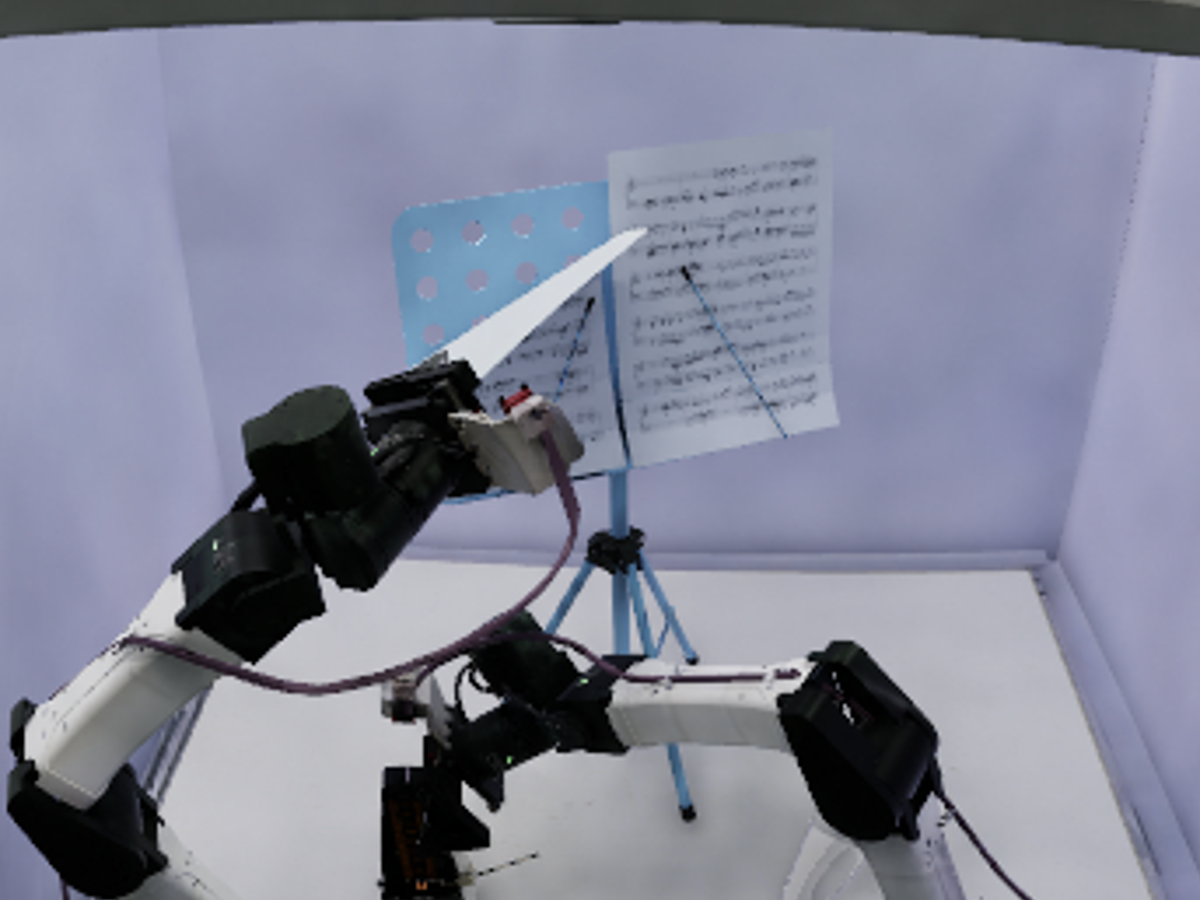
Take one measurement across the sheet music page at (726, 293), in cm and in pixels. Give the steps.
Actual size ~ 29.2 cm
Edges: (718, 140), (736, 448)
Apparent size = sqrt((736 - 718)**2 + (448 - 140)**2) = 309 px
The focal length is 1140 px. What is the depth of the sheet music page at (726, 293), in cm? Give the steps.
Distance from the camera = focal length * actual size / apparent size = 1140 * 29.2 / 309 = 107.7 cm
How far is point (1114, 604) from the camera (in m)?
1.436
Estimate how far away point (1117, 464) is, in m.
1.454
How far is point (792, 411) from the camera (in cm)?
109.5
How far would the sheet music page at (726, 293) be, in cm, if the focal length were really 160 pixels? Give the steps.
Distance from the camera = focal length * actual size / apparent size = 160 * 29.2 / 309 = 15.1 cm
